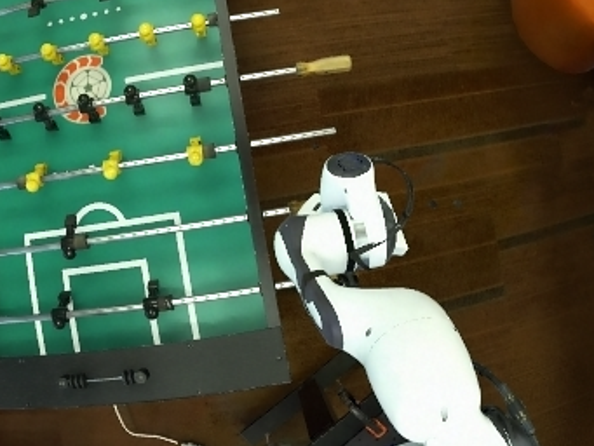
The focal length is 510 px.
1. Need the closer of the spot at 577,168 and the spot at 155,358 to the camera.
spot at 155,358
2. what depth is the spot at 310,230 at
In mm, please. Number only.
725
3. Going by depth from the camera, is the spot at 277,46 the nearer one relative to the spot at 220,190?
nope
